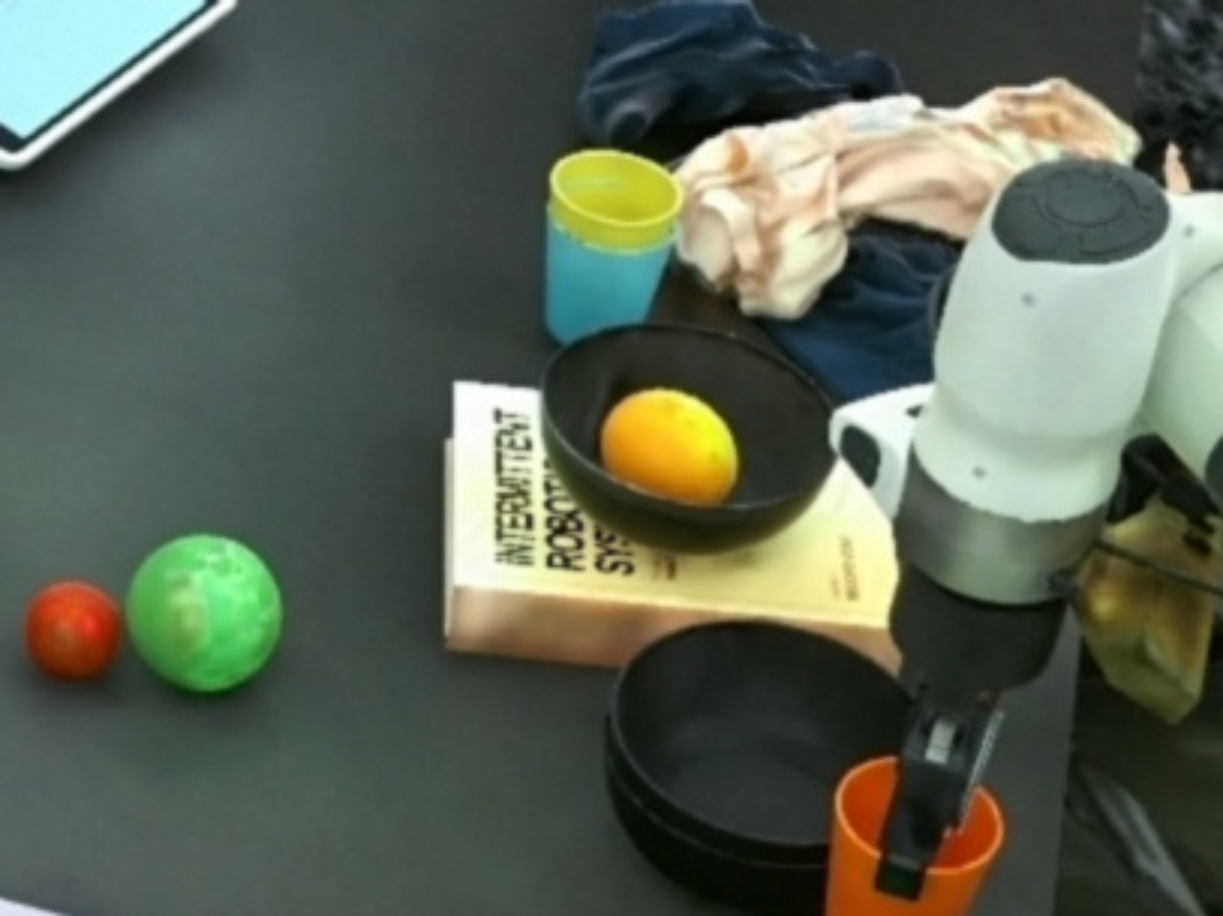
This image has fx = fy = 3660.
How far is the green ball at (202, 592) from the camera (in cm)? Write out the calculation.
Physical size ≈ 7.9 cm
Edges: (202, 534), (202, 690)
Size in the image = 690 - 534 = 156 px
Distance = focal length × physical size / size in the image = 3660 × 7.9 / 156 = 185.3 cm
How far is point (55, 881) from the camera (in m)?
1.772
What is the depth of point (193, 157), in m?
2.285
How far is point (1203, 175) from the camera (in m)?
2.520
